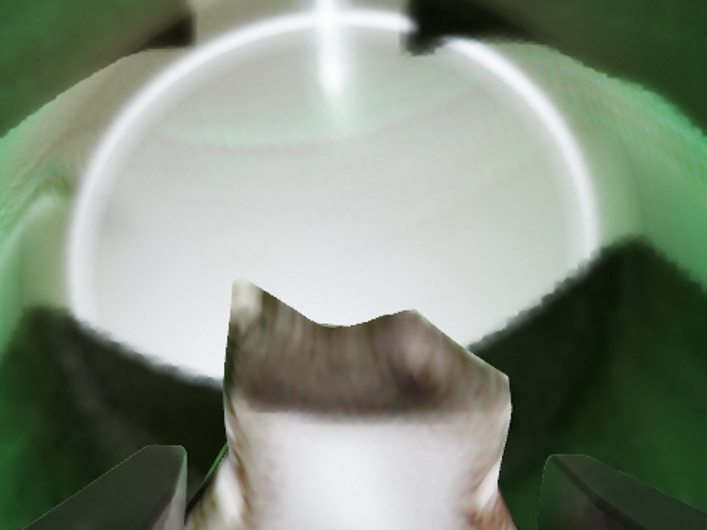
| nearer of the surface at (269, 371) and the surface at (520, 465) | the surface at (269, 371) |
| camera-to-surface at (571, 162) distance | 198 mm |
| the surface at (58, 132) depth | 178 mm |
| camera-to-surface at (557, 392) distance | 207 mm |
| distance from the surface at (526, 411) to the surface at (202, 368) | 67 mm |
